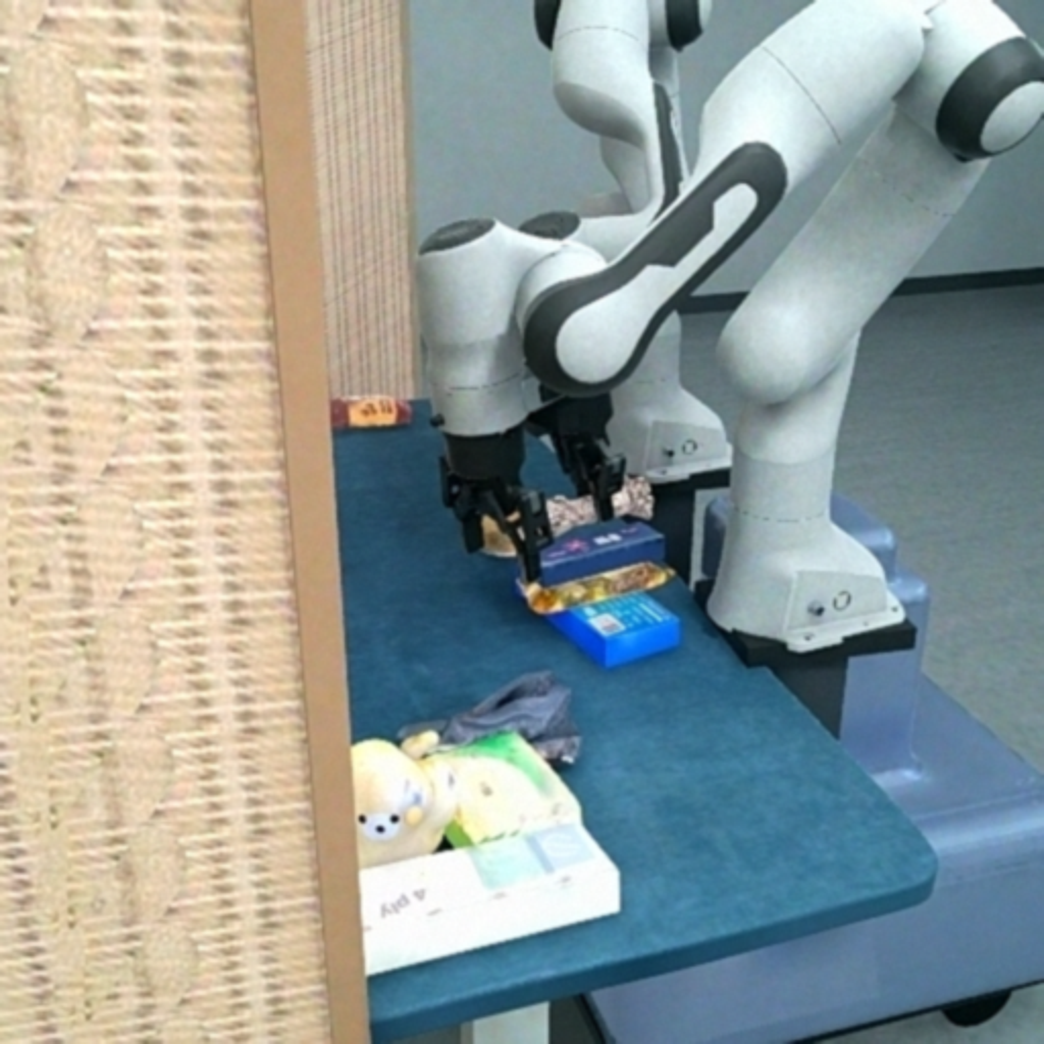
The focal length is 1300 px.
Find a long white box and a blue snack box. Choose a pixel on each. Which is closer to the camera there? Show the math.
Long white box: pixel (535, 873), depth ≈ 104.9 cm
Blue snack box: pixel (627, 622), depth ≈ 144.7 cm
Comparison: 104.9 < 144.7
Closer: long white box
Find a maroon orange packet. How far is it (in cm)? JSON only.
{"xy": [351, 408], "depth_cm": 212.8}
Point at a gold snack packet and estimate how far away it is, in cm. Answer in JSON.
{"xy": [571, 590], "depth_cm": 146.7}
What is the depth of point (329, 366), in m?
2.45
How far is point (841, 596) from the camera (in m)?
1.45
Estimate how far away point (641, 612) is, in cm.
146.9
